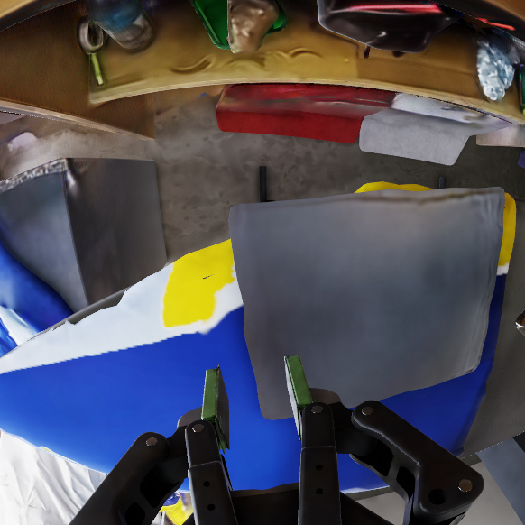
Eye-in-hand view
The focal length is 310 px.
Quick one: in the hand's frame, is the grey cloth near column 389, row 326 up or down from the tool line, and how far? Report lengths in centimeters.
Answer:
It's 1.1 cm up in the gripper's frame.
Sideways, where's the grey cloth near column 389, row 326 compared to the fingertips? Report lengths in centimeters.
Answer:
It's 8.8 cm right.
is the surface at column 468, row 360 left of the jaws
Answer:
Nope.
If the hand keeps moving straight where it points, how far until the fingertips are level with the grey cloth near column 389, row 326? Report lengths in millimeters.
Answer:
Looks like 28 mm.
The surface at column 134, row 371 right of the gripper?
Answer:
Nope.
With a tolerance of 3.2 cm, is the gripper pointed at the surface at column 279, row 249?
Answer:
Nope.
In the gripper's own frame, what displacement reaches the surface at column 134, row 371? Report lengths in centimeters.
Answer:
The gripper should go 7.9 cm left, 2.1 cm down and 3.5 cm forward.
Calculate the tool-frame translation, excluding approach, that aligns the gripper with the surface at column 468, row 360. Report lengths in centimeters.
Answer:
To line the gripper up with the surface at column 468, row 360 in its own frame, it should move 17.4 cm right and 2.9 cm down.
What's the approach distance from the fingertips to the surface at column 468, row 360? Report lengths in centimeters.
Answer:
Looks like 2.8 cm.
